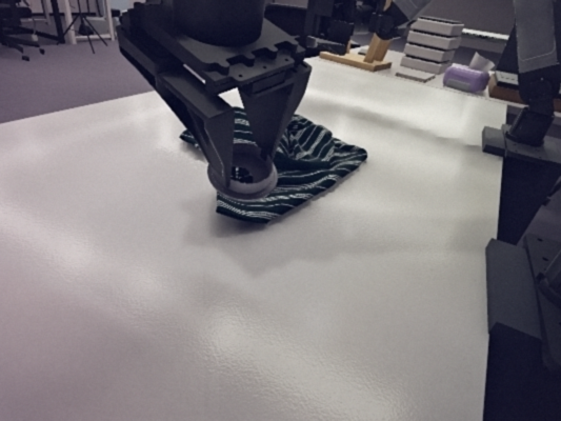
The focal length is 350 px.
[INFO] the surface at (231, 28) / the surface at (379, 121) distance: 24.9 inches
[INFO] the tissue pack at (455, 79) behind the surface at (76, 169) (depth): 27.8 inches
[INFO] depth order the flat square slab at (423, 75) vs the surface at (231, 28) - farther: The flat square slab at (423, 75)
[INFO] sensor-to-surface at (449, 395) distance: 10.0 inches
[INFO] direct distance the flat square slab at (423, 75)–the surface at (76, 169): 47.5 inches
